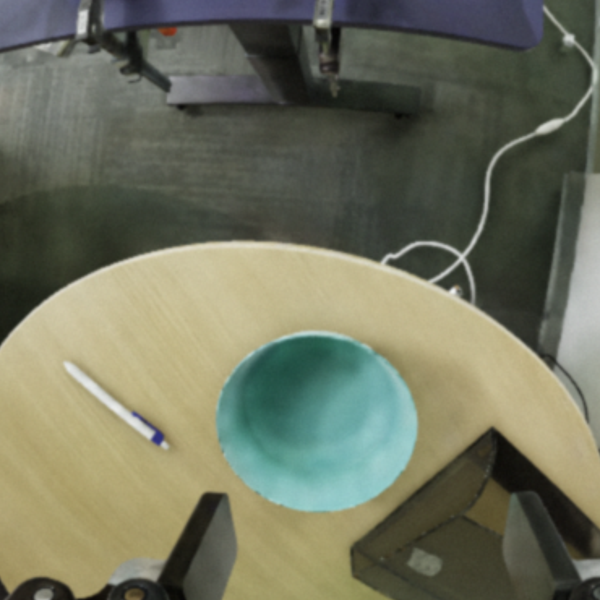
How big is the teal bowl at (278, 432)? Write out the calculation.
Real size ≈ 17.1 cm
Edges: (215, 421), (416, 421)
Size in the image = 416 - 215 = 201 px
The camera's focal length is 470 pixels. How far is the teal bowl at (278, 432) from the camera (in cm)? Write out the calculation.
Distance from the camera = focal length × real size / size in the image = 470 × 17.1 / 201 = 40.0 cm
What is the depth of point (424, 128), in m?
1.08
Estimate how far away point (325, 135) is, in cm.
107.3
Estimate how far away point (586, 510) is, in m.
0.51
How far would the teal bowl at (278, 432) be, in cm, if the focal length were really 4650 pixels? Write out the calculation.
Distance from the camera = focal length × real size / size in the image = 4650 × 17.1 / 201 = 395.6 cm
